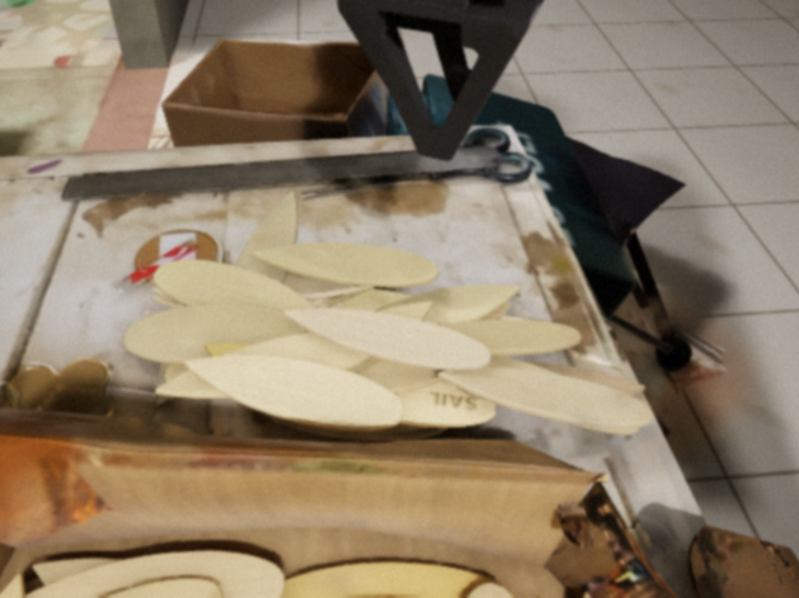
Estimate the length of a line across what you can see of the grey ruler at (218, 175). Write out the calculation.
Physical size ~ 32.3 cm
Edges: (64, 186), (502, 155)
Size in pixels = sqrt((502 - 64)**2 + (186 - 155)**2) = 439 px
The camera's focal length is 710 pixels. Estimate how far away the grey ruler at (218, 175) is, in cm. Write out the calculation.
Distance from the camera = focal length * physical size / size in pixels = 710 * 32.3 / 439 = 52.2 cm
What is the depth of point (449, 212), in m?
0.498
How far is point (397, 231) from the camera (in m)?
0.481
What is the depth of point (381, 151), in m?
0.555
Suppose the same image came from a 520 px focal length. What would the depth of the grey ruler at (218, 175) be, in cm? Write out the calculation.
Distance from the camera = focal length * physical size / size in pixels = 520 * 32.3 / 439 = 38.3 cm
